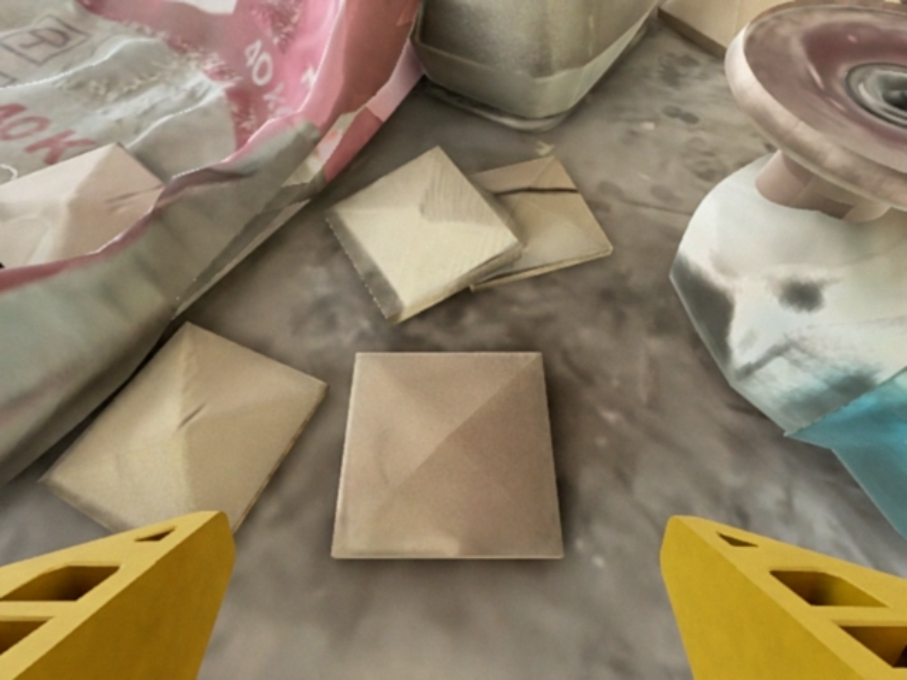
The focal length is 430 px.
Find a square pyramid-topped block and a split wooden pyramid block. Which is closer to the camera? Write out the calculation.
Square pyramid-topped block: pixel (466, 463), depth ~ 14.0 cm
Split wooden pyramid block: pixel (529, 211), depth ~ 19.7 cm
Depths: 14.0 < 19.7
Closer: square pyramid-topped block
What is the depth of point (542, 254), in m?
0.191
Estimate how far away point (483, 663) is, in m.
0.123
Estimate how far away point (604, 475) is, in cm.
14.9
